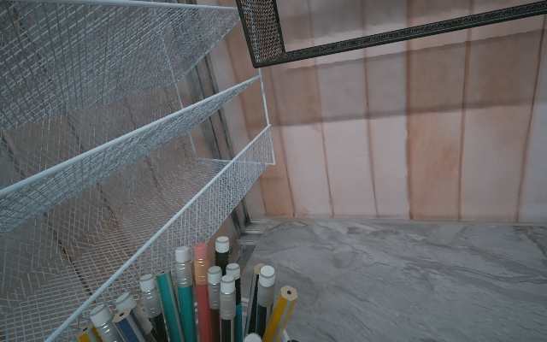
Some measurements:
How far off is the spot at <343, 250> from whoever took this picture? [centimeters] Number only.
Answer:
39.3
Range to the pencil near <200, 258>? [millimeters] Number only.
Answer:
146
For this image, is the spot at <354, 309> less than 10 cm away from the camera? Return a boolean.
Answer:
False
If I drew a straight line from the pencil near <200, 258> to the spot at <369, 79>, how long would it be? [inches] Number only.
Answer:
13.8
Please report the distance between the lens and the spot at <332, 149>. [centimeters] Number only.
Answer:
45.8
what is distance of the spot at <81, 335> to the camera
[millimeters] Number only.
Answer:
120
